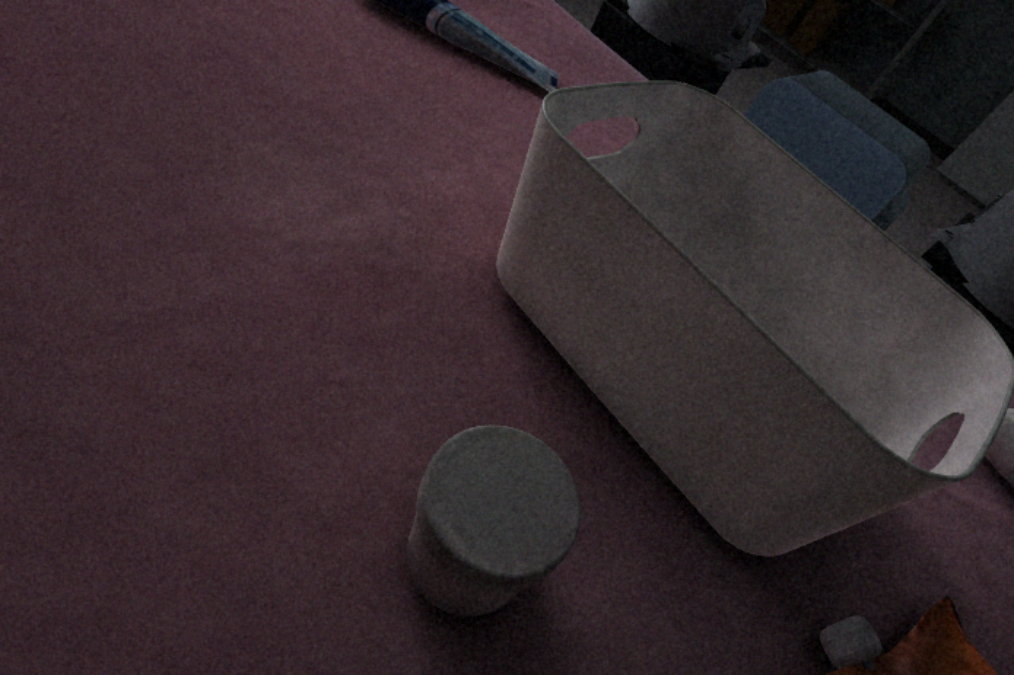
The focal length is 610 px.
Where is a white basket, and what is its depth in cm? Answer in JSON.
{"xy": [762, 260], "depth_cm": 38.8}
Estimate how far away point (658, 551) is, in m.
0.276
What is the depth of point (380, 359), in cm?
28.4
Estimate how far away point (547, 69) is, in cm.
55.1
